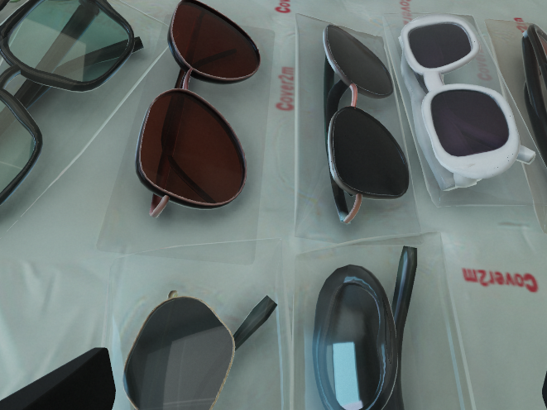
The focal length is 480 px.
### Distance, pixel (40, 396) to the reddish-brown sunglasses at (185, 173), in cm? Return JSON.
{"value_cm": 15.2}

### how far away is the reddish-brown sunglasses at (185, 173) from the camera in this shot
Answer in cm. Return JSON.
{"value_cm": 22.9}

### How far is pixel (63, 377) from me, looking through this camera, in cm? Return JSON.
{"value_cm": 9.2}

### Does pixel (74, 383) appear deeper in the image than pixel (231, 80)? Return JSON.
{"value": false}

### What's the distance to pixel (7, 401) from the camera position, in cm? Return JSON.
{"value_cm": 8.3}

### Pixel (205, 6) or pixel (40, 396), which one's closer? Return JSON.
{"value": "pixel (40, 396)"}

### From the camera, how far is pixel (390, 334), in cm? Return JSON.
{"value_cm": 18.2}

